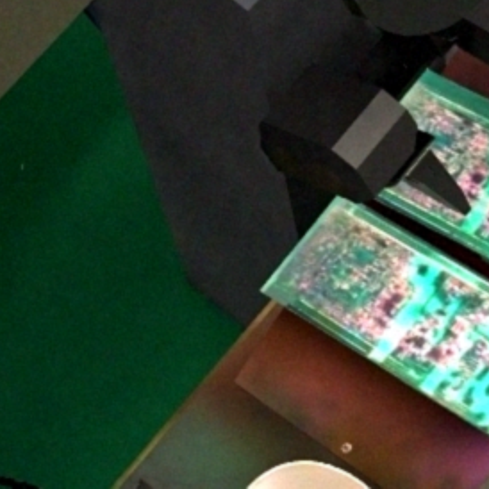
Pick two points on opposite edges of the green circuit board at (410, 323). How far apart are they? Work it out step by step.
Real size: about 6.2 cm
Endpoints: (383, 367), (452, 257)
Size in the image = sqrt((452 - 383)^2 + (367 - 257)^2) = 130 px
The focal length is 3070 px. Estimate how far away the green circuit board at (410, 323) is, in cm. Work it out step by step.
Depth = focal length * real size / size in the image = 3070 * 6.2 / 130 = 146.4 cm
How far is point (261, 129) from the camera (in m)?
1.251
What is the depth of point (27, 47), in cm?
53.7
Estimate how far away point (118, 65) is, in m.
1.824
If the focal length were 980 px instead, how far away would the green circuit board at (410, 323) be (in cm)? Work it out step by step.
Depth = focal length * real size / size in the image = 980 * 6.2 / 130 = 46.7 cm
